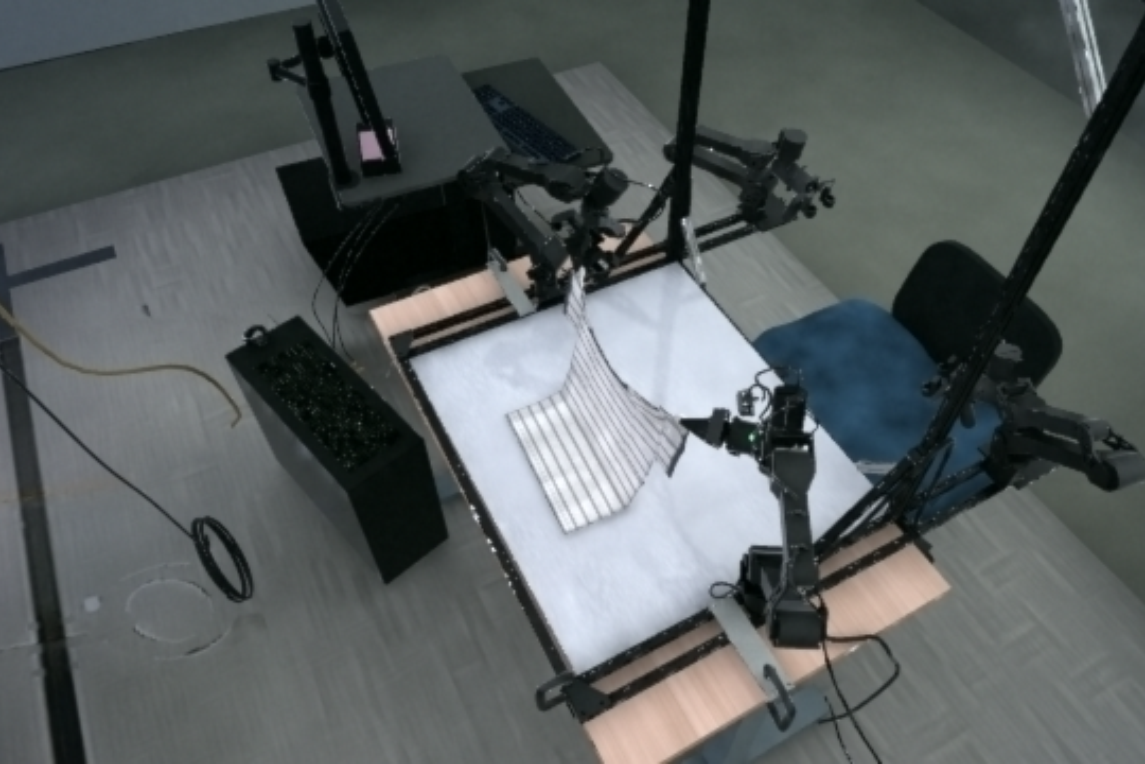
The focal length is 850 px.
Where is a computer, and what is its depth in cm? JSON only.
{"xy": [323, 436], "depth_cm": 210.3}
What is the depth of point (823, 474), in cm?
179.0
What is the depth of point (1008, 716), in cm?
223.8
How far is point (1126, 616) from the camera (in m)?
2.428
